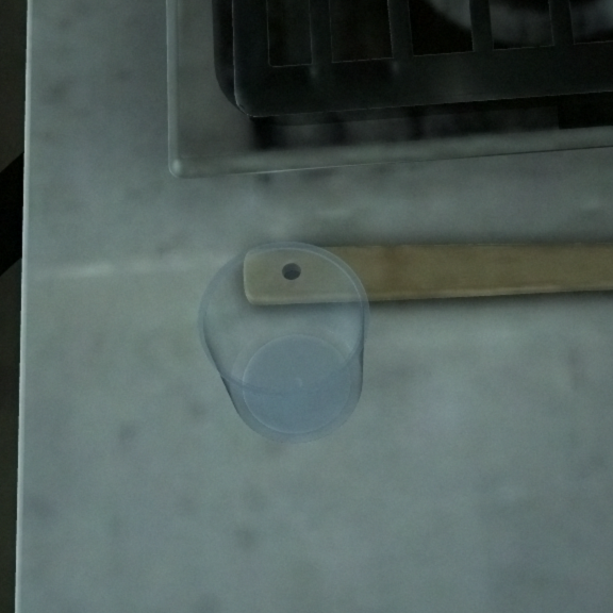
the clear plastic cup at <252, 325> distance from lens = 36 in
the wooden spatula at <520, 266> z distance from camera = 37 in
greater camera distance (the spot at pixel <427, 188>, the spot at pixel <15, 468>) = the spot at pixel <15, 468>
